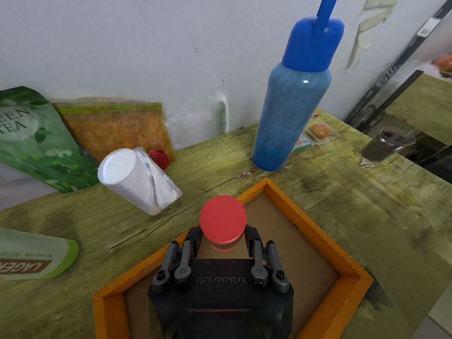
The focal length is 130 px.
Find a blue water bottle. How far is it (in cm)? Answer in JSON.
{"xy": [296, 87], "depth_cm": 21.3}
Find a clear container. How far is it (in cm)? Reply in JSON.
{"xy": [388, 135], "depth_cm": 40.8}
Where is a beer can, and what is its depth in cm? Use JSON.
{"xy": [27, 256], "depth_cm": 20.6}
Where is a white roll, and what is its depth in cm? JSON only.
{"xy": [142, 190], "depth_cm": 25.1}
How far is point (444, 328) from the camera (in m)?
0.43
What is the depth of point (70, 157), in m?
0.30
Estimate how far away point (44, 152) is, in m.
0.27
